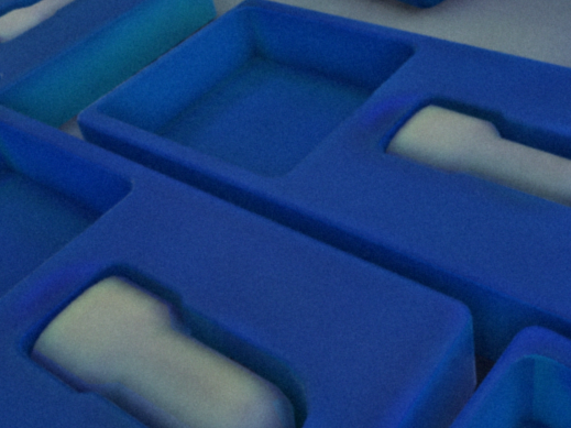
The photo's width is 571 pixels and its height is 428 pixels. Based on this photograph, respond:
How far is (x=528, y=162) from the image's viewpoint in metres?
0.167

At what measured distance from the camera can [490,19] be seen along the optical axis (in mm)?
258

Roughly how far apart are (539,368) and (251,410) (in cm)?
5.2

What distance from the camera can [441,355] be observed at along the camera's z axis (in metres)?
0.133

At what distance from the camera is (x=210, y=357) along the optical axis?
0.480 feet

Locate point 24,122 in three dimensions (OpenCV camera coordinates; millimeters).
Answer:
(-74, -27, 216)

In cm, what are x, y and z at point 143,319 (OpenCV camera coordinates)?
(-2.8, 2.1, 15.4)

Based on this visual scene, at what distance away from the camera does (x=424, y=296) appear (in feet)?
0.471

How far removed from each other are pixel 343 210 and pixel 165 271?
4.1cm

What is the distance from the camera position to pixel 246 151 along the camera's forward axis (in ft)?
0.731

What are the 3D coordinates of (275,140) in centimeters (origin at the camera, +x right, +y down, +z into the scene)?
(-0.3, -2.3, 22.4)

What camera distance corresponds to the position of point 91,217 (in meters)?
0.213

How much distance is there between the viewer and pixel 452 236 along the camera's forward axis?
0.154 metres

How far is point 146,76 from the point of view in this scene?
0.744 feet
